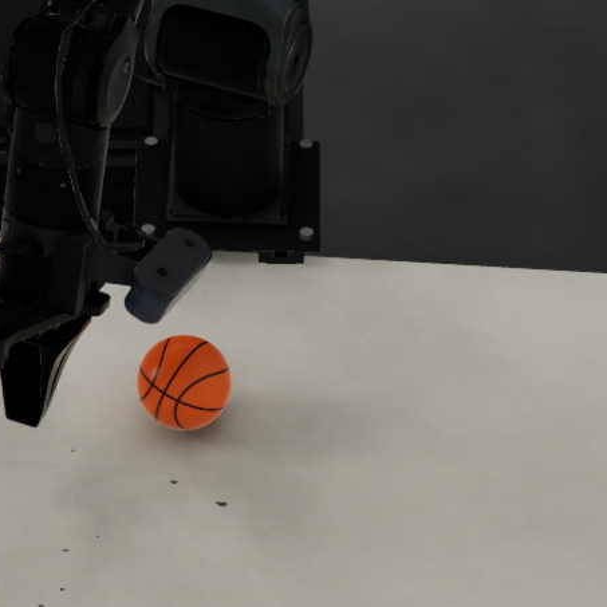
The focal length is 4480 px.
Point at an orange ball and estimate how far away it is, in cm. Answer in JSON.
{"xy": [168, 387], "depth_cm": 279.5}
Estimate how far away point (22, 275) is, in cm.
266.6
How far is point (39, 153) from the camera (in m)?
2.627
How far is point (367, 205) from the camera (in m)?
4.203
